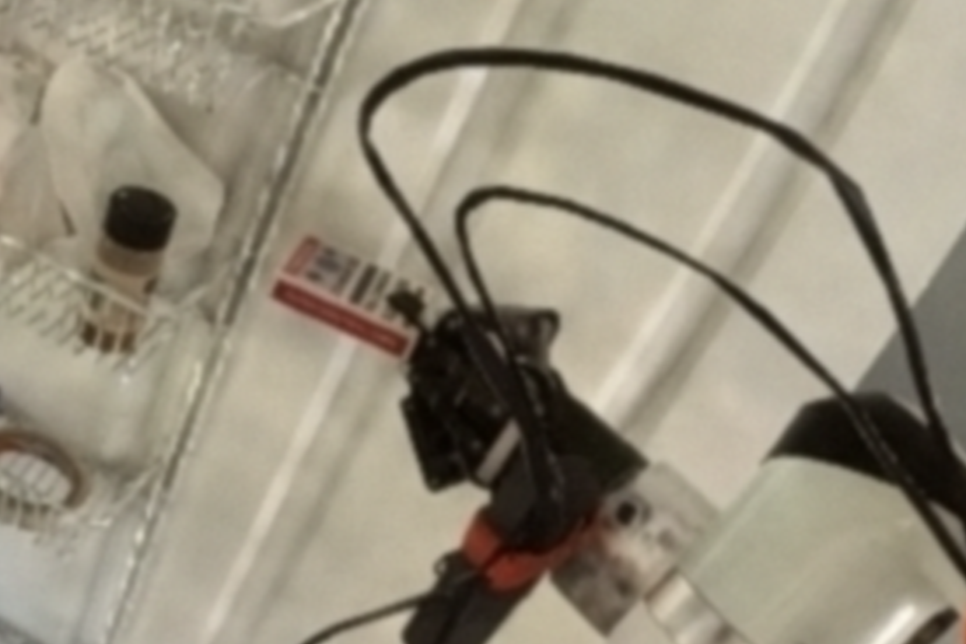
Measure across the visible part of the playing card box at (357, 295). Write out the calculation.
Actual size ≈ 7.6 cm
Edges: (282, 262), (402, 316)
Size in pixels = √((402 − 282)² + (316 − 262)²) = 132 px
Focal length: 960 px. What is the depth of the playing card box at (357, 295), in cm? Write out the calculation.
Depth = focal length × actual size ÷ size in pixels = 960 × 7.6 ÷ 132 = 55.3 cm
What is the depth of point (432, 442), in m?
0.55
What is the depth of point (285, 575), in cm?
78.8
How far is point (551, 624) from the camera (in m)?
0.73
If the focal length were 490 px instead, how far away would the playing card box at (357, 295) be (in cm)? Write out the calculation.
Depth = focal length × actual size ÷ size in pixels = 490 × 7.6 ÷ 132 = 28.2 cm
